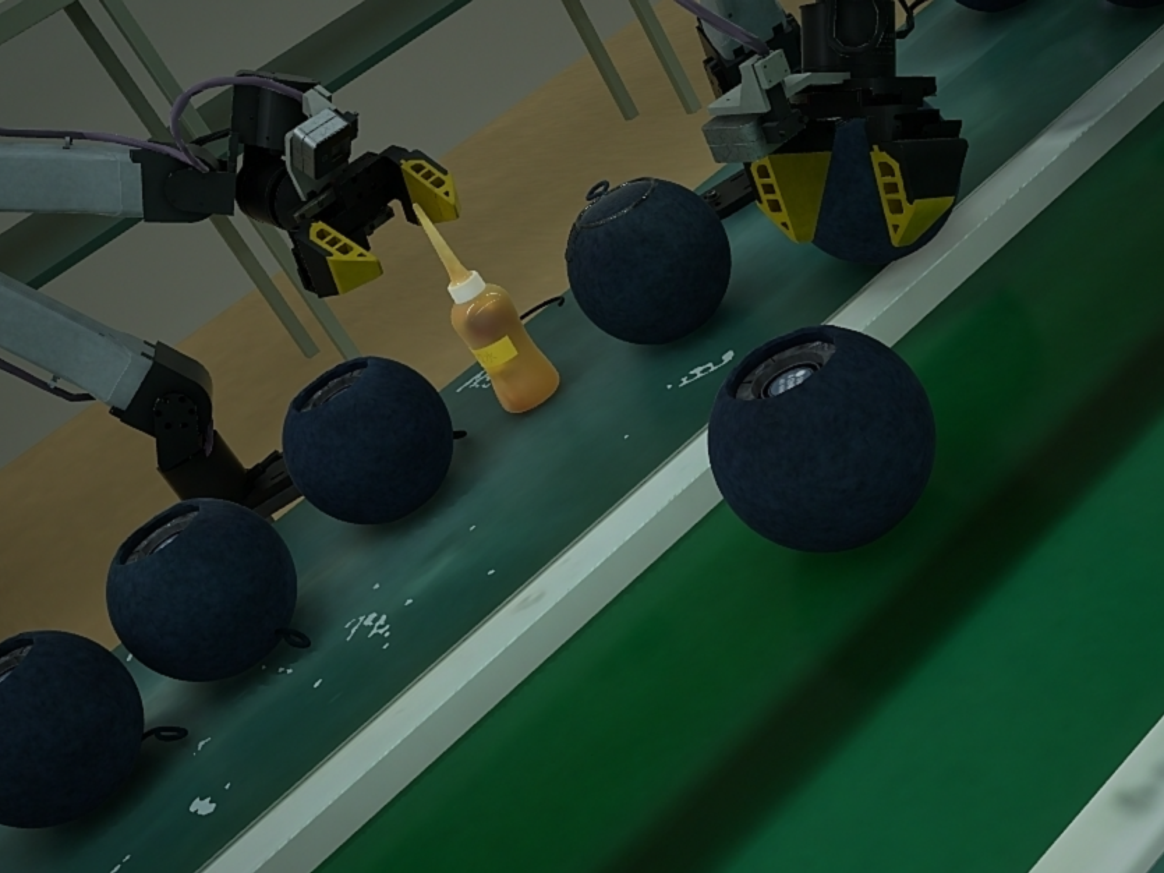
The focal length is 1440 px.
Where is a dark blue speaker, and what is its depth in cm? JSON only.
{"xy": [625, 261], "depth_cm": 108.4}
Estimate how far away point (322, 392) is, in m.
1.121
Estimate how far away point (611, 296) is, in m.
1.097
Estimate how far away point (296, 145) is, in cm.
112.1
